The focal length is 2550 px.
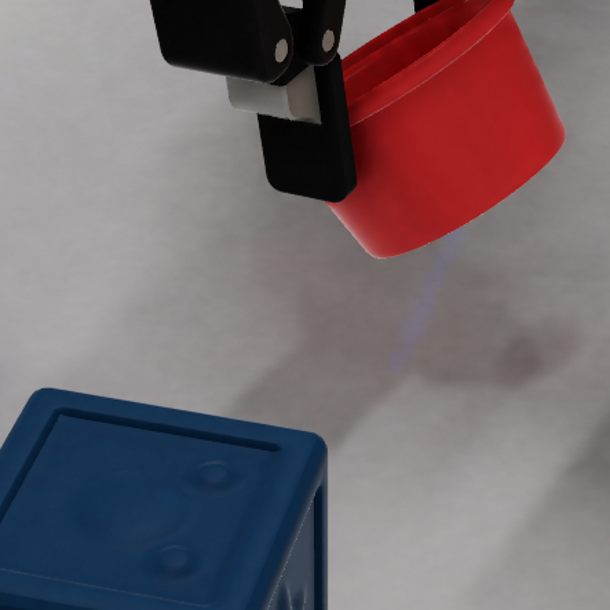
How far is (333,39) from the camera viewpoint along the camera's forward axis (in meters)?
0.57

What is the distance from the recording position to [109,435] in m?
0.44

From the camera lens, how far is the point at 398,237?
23.71 inches

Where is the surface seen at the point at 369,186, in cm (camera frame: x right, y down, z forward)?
(1.5, -2.8, 59.6)

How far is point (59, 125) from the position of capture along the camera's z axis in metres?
0.72

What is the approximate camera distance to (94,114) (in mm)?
725

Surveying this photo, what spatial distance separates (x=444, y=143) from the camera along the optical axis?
0.59m

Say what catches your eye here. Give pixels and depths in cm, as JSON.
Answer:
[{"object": "red cup", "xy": [434, 81], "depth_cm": 58.4}]

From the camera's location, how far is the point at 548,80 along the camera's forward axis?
0.74 meters

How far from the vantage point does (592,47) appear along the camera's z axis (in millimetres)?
753

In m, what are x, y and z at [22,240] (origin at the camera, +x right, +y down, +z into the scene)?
(-0.074, -0.017, 0.676)
